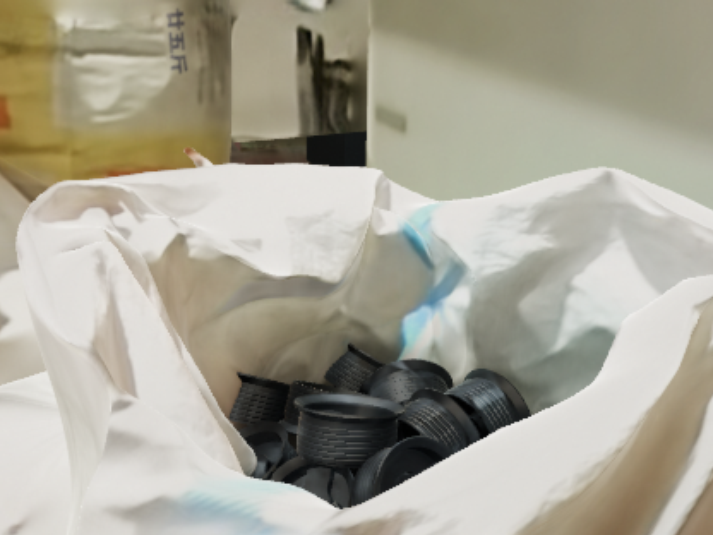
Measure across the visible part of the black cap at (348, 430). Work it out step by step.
Real span ≈ 6.6 cm
Endpoints: (298, 428), (397, 433)
Span in the image = √((397 − 298)² + (433 − 428)²) = 99 px
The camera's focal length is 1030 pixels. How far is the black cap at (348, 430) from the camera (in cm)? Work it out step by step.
Distance from the camera = focal length × real span ÷ span in the image = 1030 × 6.6 ÷ 99 = 68.7 cm
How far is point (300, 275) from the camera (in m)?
0.708
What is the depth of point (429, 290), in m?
0.811
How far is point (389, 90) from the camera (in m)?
1.410
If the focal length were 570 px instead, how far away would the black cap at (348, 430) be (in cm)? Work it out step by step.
Distance from the camera = focal length × real span ÷ span in the image = 570 × 6.6 ÷ 99 = 38.0 cm
